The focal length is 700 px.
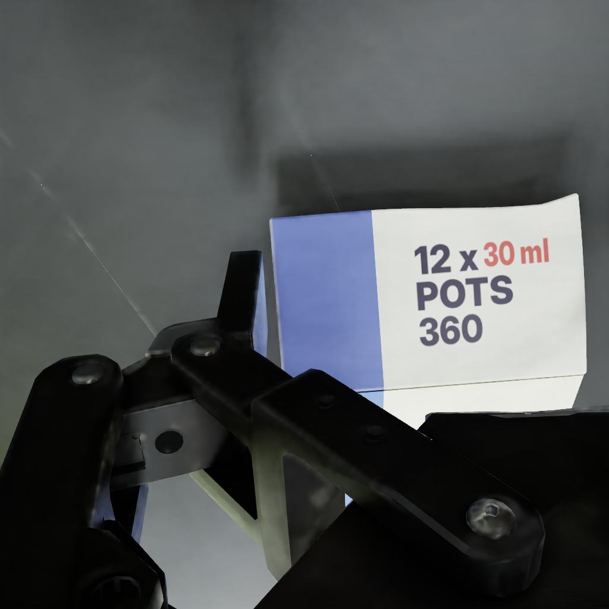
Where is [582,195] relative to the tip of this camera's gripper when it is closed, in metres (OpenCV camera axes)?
(0.038, -0.016, 0.009)

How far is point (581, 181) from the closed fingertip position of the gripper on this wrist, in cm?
4.2

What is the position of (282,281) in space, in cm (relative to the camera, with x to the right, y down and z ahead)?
(-0.5, -0.5, 16.4)

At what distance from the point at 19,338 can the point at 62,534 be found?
143 millimetres

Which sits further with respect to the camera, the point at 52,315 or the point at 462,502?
the point at 52,315

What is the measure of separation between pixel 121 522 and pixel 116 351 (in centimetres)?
11.3

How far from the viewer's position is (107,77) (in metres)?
0.151

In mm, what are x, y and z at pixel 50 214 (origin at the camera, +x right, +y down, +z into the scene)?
(-64, -23, 177)

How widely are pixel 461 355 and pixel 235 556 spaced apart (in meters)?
0.212

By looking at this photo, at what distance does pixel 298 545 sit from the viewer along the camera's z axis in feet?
0.344

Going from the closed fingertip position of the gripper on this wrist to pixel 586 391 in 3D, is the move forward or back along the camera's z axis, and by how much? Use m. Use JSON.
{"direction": "forward", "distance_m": 0.074}

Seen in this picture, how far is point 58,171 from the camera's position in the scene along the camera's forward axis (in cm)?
16.8

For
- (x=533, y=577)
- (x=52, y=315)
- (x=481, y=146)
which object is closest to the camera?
(x=533, y=577)

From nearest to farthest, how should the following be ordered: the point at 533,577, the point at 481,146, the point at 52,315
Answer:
the point at 533,577
the point at 481,146
the point at 52,315

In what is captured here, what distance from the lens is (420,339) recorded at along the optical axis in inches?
6.49

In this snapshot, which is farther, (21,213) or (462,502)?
(21,213)

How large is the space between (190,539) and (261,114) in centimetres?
22.2

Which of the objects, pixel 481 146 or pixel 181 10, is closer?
pixel 181 10

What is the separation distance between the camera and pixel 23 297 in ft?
0.652

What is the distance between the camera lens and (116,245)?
186 millimetres

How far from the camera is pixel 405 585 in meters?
0.076

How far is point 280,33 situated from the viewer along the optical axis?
0.145 metres

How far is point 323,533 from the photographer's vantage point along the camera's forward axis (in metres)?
0.084

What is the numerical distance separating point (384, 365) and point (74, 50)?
97mm

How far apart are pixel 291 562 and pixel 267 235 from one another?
0.099 metres

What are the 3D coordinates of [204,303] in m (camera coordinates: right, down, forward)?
(-0.029, 0.000, 0.204)

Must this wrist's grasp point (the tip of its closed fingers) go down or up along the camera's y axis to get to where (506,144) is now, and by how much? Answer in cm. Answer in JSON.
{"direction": "up", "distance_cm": 2.7}
